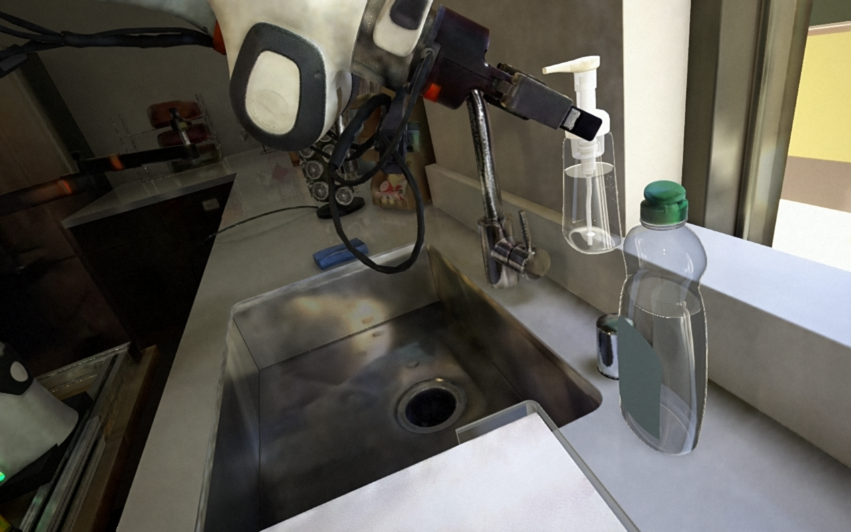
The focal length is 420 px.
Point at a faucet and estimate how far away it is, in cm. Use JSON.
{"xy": [496, 238], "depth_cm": 62.1}
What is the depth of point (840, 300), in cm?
33.7
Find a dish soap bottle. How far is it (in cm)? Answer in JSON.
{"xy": [670, 271], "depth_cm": 28.7}
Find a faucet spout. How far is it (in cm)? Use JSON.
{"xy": [491, 181], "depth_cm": 59.4}
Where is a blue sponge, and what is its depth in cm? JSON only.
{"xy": [330, 258], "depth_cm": 88.3}
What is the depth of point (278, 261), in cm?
98.8
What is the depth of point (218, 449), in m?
0.53
